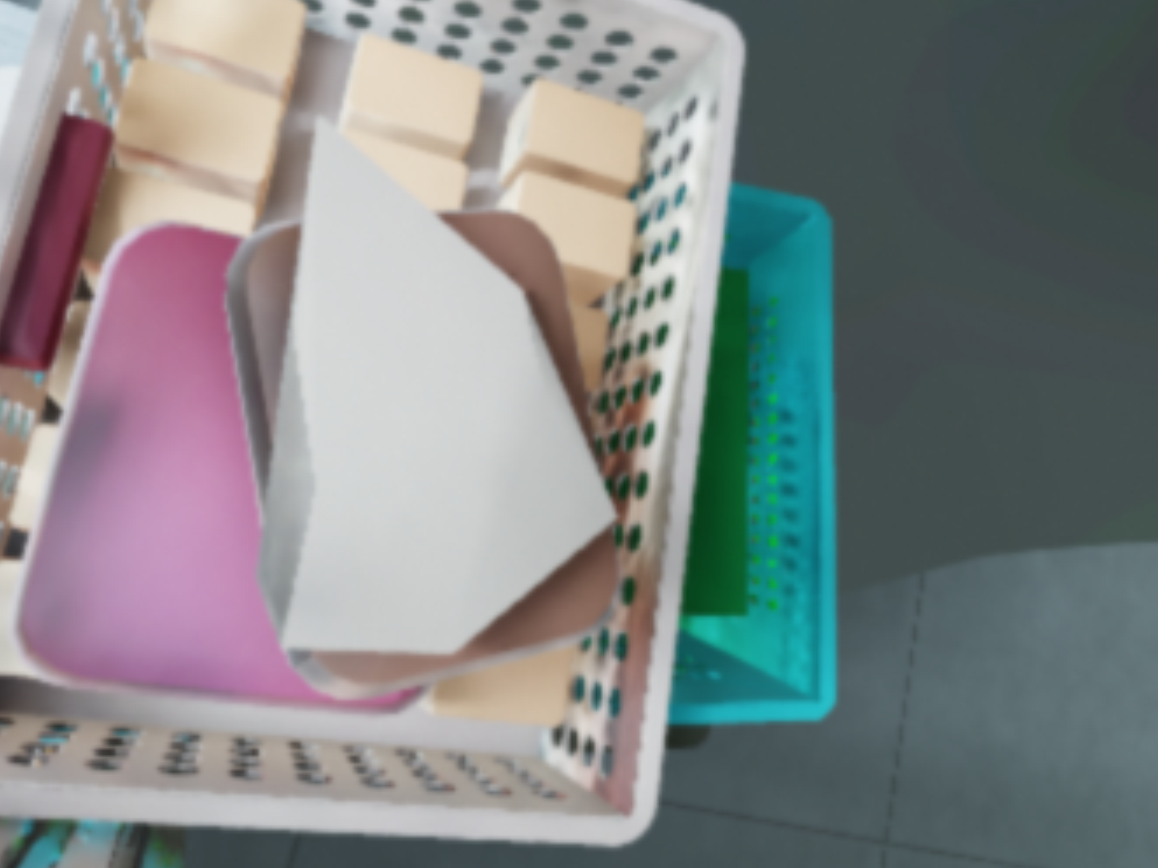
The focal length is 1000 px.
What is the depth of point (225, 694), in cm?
23.4
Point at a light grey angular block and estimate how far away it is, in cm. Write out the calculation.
Position in the image: (467, 498)
Edges: (283, 379), (576, 418)
Size in the image = √((576 - 283)² + (418 - 379)²) = 296 px
True size ≈ 6.2 cm
Depth = focal length · true size / size in the image = 1000 · 6.2 / 296 = 20.9 cm
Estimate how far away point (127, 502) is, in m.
0.227
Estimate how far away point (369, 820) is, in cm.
25.8
